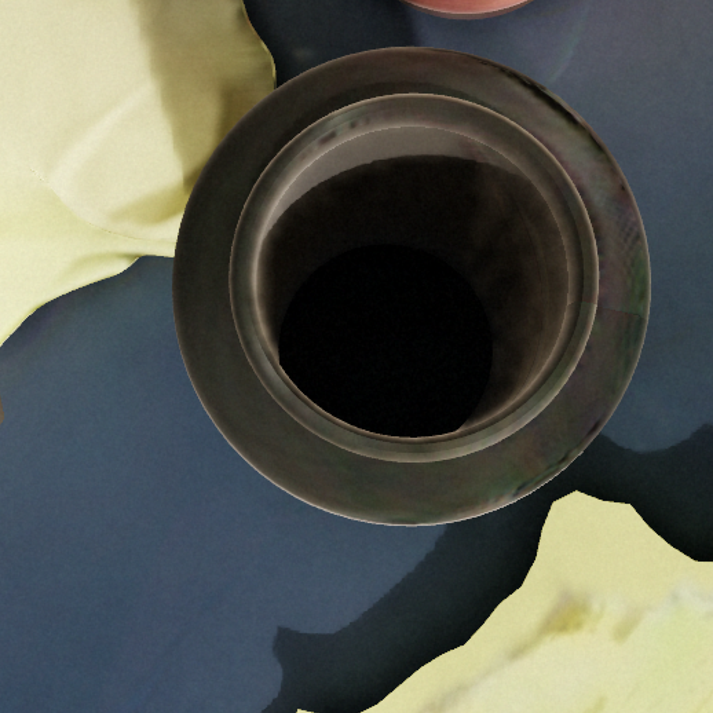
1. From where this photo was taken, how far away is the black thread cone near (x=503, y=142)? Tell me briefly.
The depth is 10.2cm.
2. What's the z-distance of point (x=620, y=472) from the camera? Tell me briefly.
About 21.6cm.
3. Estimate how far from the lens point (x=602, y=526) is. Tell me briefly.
I'd estimate 20.1cm.
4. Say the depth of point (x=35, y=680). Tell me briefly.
Somewhere near 22.7cm.
